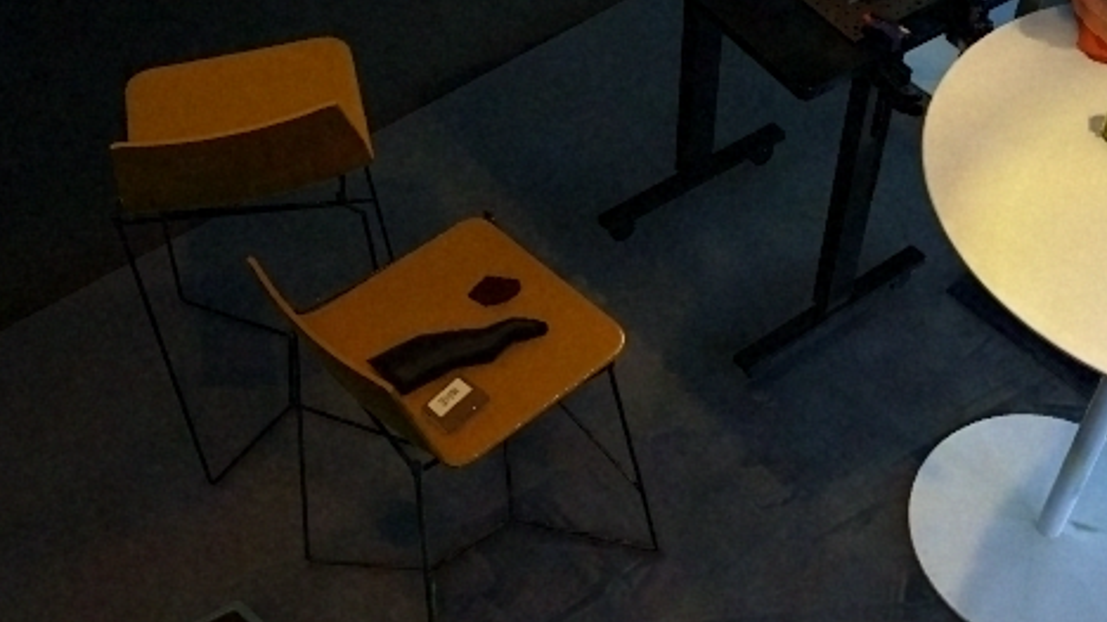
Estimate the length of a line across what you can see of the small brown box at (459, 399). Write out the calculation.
Physical span ≈ 9.4 cm
Opposite edges: (433, 422), (476, 385)
Apparent span = √((476 − 433)² + (422 − 385)²) = 57 px
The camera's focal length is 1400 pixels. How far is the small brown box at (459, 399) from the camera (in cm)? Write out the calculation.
Distance = focal length × physical span / apparent span = 1400 × 9.4 / 57 = 230.9 cm
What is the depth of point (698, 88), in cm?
322.3
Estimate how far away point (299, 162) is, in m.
2.393
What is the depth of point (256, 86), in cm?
266.9
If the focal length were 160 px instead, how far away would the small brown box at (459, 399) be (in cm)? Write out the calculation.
Distance = focal length × physical span / apparent span = 160 × 9.4 / 57 = 26.4 cm
